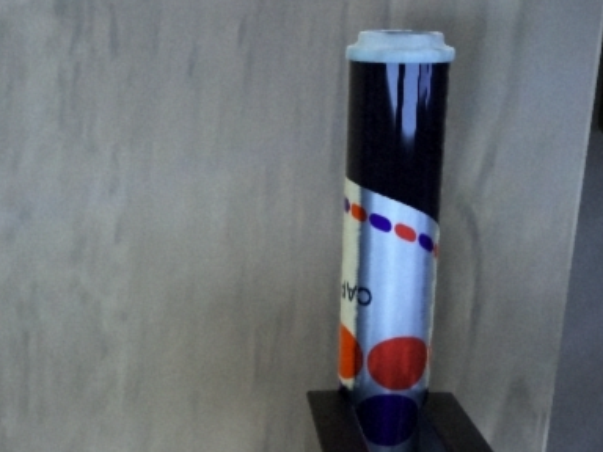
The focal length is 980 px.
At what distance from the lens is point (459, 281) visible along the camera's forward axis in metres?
0.20

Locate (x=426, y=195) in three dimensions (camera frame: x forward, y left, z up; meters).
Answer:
(0.152, -0.019, 0.005)

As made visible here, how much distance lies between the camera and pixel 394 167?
0.15 m

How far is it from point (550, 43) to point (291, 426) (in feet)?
0.29

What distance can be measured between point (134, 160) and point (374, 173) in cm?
5.4

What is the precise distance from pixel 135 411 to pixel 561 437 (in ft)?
2.82

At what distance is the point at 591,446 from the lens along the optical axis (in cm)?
99.3

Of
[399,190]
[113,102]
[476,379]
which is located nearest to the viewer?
[399,190]

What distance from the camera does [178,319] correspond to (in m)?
0.19

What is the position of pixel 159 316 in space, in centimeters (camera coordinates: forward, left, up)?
(19.2, 2.8, -1.8)

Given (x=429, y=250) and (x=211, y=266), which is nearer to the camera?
(x=429, y=250)

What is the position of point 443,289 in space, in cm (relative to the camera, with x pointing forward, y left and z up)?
(19.6, -2.8, -1.3)

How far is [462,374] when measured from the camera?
20.1cm

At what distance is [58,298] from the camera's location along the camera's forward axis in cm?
18.9

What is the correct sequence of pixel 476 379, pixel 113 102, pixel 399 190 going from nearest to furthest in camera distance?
pixel 399 190 < pixel 113 102 < pixel 476 379

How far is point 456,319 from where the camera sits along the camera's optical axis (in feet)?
0.65

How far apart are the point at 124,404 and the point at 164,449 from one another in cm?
1.3

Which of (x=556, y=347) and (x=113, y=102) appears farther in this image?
(x=556, y=347)

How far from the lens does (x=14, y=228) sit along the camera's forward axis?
0.606 feet

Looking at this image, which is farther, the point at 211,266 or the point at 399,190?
the point at 211,266

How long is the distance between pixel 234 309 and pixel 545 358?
0.210 ft

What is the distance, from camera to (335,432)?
150 mm

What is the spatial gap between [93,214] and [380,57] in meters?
0.07
